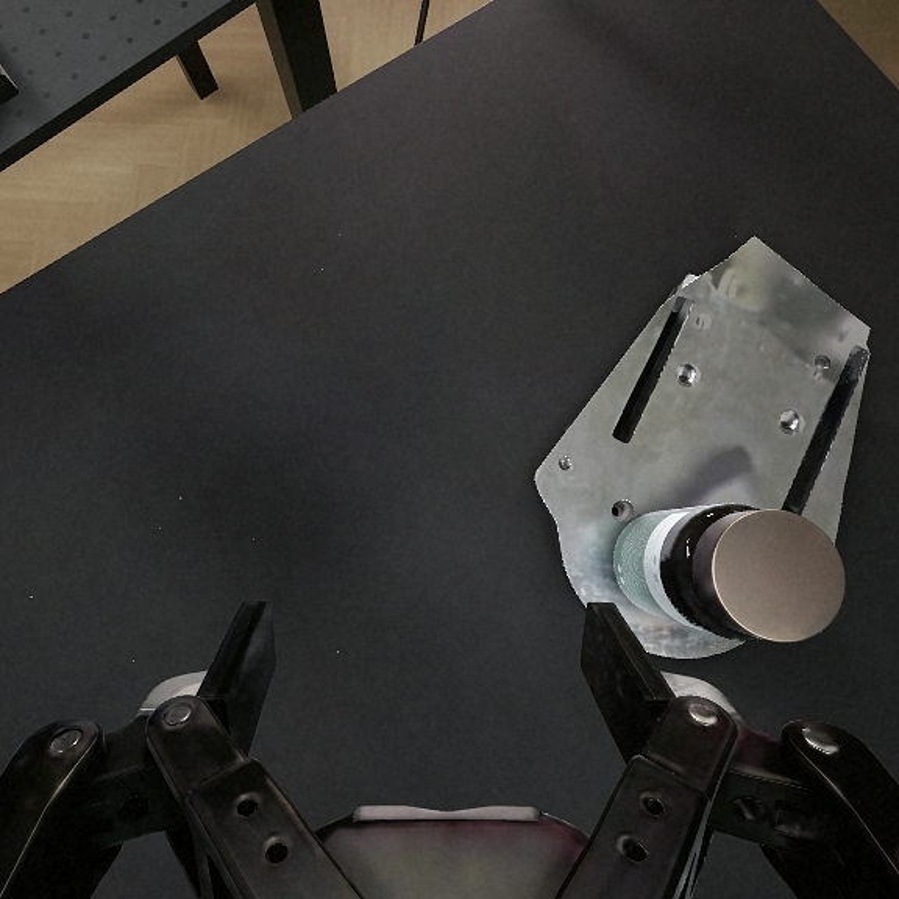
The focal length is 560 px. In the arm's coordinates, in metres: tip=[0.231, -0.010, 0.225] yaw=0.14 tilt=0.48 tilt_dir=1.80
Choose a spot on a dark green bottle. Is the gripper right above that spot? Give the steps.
Dark green bottle: pixel (781, 550)
Where the gripper would land: (426, 567)
Offset right in the image ≈ 0.148 m
Offset up in the image ≈ 0.014 m
Image right, in the arm's axes = (cos(yaw), sin(yaw)) = (cos(0.14), sin(0.14)) = (0.990, 0.140)
Image up, in the arm's axes = (-sin(yaw), cos(yaw)) = (-0.140, 0.990)
Move = offset right × image right + offset up × image up = 0.148 × (0.990, 0.140) + 0.014 × (-0.140, 0.990) = (0.145, 0.035) m
Target = tip + move = (0.231, -0.010) + (0.145, 0.035) = (0.376, 0.025) m
Distance to move = √(0.145² + 0.035²) = 0.149 m
Lined up (within 0.02 m)? 0.149 ≥ 0.02, so no
